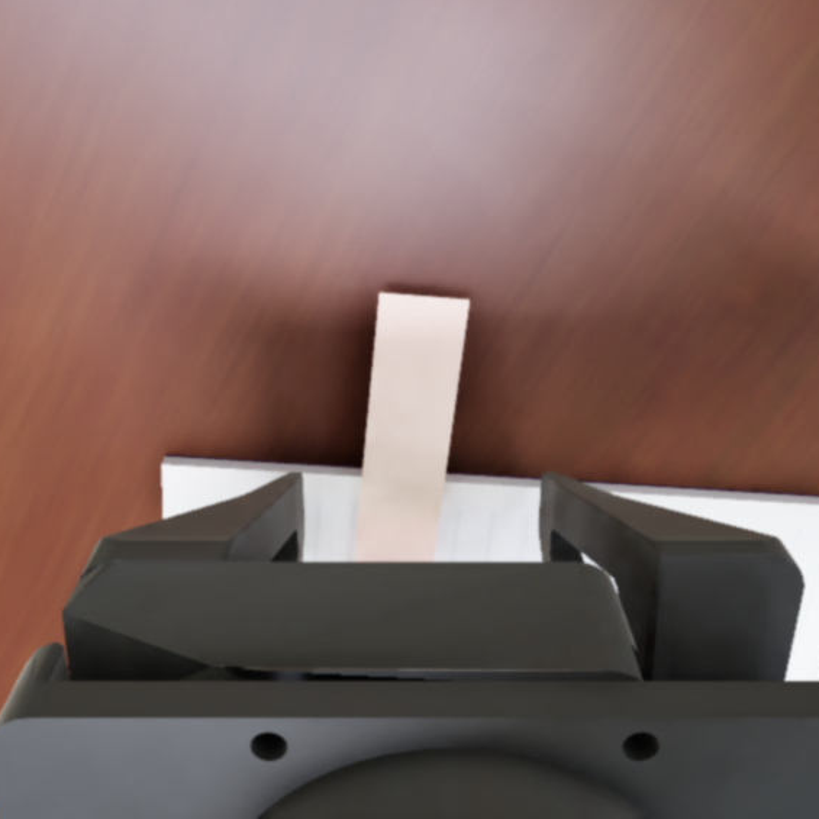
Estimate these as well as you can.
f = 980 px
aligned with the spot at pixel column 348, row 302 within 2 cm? Nope.
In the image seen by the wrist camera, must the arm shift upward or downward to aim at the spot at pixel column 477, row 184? Up from the camera's view.
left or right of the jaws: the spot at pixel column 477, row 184 For the spot at pixel column 477, row 184, it's right.
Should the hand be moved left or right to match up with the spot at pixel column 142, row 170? From what I can see, left.
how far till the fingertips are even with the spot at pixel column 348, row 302 1.4 cm more.
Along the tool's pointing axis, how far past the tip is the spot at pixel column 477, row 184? It's 1.4 cm.
